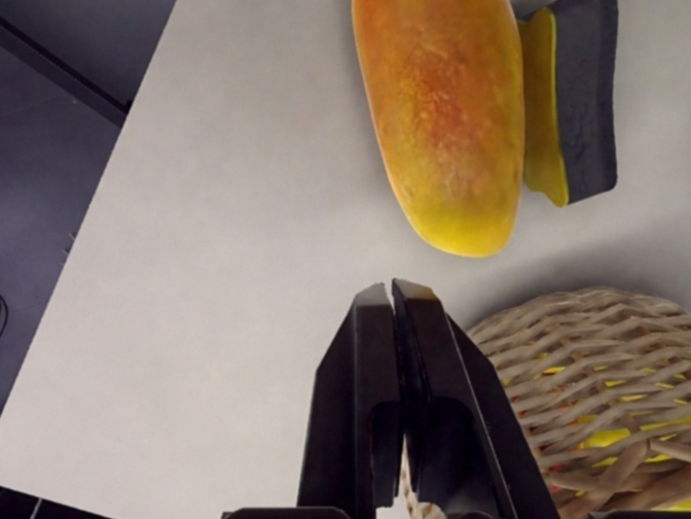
Query: what depth is the wicker basket at (503, 329) at
[millimeters]
Result: 171 mm.
Query: what depth is the point at (282, 83) at
[millimeters]
Result: 141 mm.
Query: what depth is the point at (677, 0) at
[millimeters]
Result: 125 mm.
Query: what depth is the point at (142, 400) at
[millimeters]
Result: 228 mm.
Query: what depth is the point at (111, 436) at
[millimeters]
Result: 245 mm.
Query: what depth is the point at (450, 278) at
[millimeters]
Result: 182 mm.
